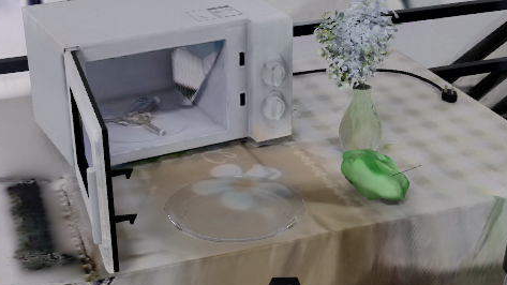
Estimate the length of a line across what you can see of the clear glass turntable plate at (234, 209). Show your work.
Physical size ≈ 24.5 cm
Edges: (164, 208), (305, 208)
Size in the image = 305 - 164 = 141 px
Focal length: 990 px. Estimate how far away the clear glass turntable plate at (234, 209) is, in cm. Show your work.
Depth = focal length * physical size / size in the image = 990 * 24.5 / 141 = 172.0 cm
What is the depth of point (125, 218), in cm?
149.4
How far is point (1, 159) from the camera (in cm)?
192.6
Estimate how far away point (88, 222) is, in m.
1.70
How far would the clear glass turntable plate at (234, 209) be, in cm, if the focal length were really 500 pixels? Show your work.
Depth = focal length * physical size / size in the image = 500 * 24.5 / 141 = 86.9 cm
